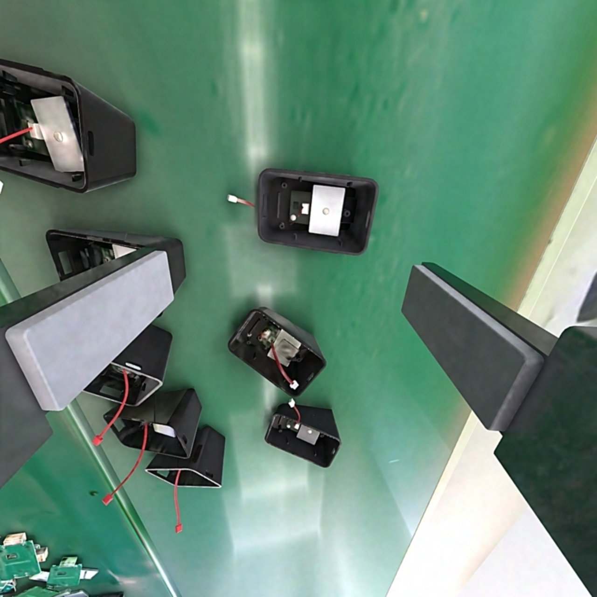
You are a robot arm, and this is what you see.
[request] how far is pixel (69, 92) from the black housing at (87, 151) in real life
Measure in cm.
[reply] 2.6cm.
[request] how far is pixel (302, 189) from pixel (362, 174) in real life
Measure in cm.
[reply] 4.1cm.
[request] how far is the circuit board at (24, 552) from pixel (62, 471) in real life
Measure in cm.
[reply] 11.8cm.
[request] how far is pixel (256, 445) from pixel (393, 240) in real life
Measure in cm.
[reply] 24.0cm.
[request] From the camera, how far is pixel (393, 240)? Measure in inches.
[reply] 7.7in.
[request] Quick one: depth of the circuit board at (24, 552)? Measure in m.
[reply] 0.255m.
